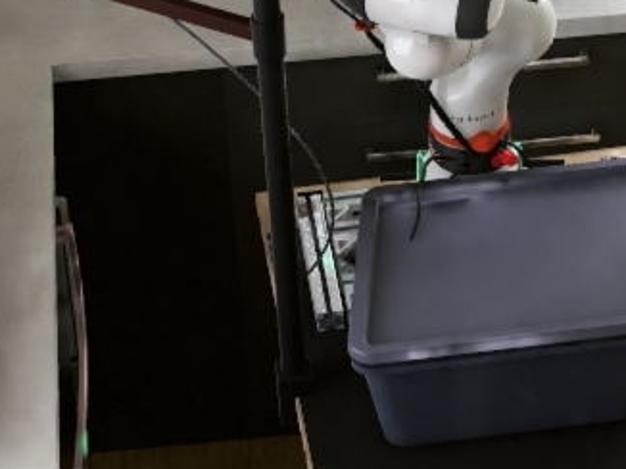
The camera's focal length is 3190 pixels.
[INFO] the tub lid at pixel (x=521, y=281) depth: 4.37 m.
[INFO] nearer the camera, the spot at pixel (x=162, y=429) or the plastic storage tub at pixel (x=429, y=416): The plastic storage tub at pixel (x=429, y=416).
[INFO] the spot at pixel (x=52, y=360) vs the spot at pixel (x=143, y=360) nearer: The spot at pixel (x=52, y=360).
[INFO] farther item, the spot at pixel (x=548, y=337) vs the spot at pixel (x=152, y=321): The spot at pixel (x=152, y=321).
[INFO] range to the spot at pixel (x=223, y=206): 5.17 m.
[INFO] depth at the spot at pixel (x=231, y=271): 5.26 m.
